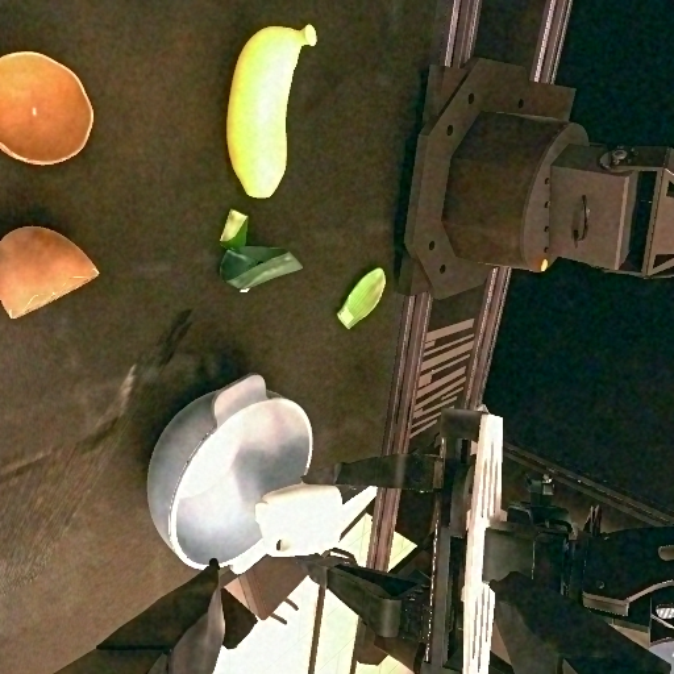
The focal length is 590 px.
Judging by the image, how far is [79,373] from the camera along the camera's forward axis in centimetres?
32.6

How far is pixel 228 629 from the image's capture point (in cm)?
176.1

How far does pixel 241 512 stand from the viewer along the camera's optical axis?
43.4 cm

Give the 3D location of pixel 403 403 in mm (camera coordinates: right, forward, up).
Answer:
(67, 598, -67)

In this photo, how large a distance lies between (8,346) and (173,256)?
0.101 metres

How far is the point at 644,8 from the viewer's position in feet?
1.879

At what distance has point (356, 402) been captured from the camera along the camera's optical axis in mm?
558

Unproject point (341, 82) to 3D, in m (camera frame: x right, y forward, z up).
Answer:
(0.003, 0.405, 0.175)

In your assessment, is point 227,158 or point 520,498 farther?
point 520,498

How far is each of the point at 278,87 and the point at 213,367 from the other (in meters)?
0.184

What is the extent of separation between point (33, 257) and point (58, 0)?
0.371ft

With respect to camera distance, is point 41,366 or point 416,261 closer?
point 41,366

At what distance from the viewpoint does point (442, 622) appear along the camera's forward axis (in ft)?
1.020

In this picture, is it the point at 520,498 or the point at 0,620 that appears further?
the point at 520,498

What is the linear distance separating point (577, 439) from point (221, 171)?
541 millimetres

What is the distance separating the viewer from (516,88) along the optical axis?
53.0 cm

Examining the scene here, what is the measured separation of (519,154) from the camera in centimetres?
45.6

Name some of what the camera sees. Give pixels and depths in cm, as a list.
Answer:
- toy banana [271, 75]: 31.4 cm
- egg shell [29, 278]: 25.2 cm
